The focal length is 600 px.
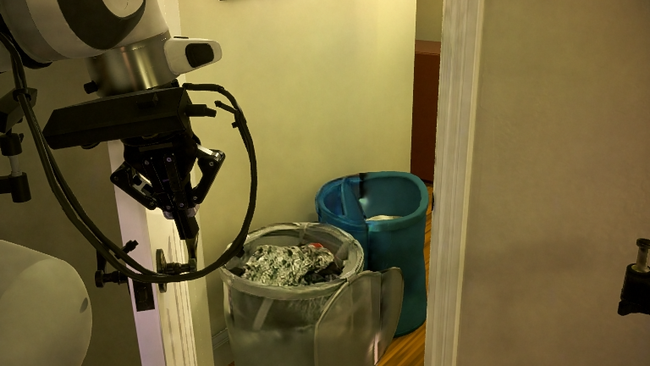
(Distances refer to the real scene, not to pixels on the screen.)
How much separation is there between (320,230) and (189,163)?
4.814 ft

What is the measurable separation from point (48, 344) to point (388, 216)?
2.142m

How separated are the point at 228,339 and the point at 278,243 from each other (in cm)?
37.4

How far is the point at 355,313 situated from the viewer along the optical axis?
1.765 m

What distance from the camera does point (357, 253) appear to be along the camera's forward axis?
6.127ft

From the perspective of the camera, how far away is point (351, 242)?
6.404ft

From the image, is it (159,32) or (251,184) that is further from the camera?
(159,32)

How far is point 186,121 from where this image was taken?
1.760 feet

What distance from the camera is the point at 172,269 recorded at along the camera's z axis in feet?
2.915

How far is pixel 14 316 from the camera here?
0.328 m

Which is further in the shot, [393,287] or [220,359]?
[220,359]

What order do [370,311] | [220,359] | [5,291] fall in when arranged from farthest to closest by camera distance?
[220,359]
[370,311]
[5,291]

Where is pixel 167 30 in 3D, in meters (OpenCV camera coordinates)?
(-0.156, -0.150, 0.594)

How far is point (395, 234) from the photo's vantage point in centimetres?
212.5

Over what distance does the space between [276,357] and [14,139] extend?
1079 millimetres

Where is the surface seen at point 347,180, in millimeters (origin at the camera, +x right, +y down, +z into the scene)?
(86, -8, 2309)

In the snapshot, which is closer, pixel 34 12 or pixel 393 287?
pixel 34 12

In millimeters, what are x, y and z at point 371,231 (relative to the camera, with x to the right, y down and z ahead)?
(165, 171, 2113)

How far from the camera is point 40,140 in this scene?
17.19 inches

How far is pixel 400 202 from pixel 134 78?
1929mm

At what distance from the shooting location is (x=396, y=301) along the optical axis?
1.945 meters

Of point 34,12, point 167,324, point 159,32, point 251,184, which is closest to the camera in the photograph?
point 34,12

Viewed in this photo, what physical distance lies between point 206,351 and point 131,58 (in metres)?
1.497
